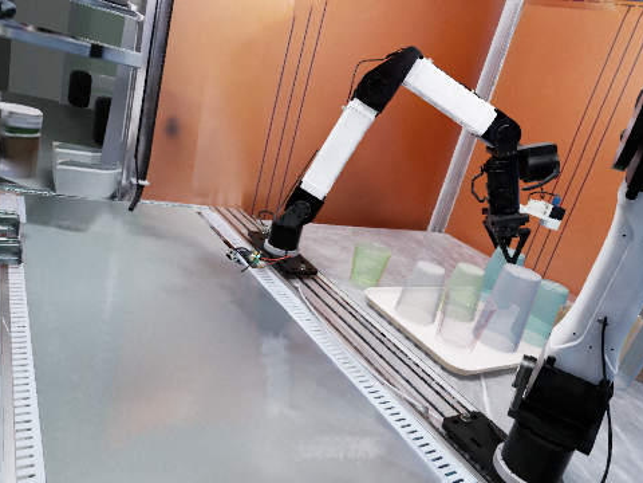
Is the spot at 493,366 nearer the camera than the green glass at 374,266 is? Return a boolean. true
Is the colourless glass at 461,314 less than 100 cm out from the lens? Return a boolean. true
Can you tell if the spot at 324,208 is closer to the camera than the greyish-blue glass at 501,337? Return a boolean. false
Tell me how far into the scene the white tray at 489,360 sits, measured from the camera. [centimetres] about 78.5 cm
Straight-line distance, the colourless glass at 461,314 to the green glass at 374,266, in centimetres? about 21.8 cm
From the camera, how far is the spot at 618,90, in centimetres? about 120.2 cm
